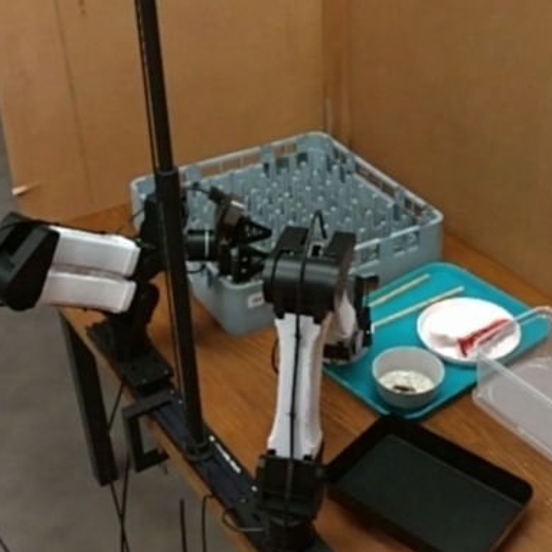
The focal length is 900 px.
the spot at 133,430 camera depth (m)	1.47
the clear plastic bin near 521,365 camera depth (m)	1.55
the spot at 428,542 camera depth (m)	1.20
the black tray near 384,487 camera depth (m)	1.34
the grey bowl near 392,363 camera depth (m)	1.54
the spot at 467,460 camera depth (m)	1.34
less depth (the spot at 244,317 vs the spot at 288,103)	spot at 244,317
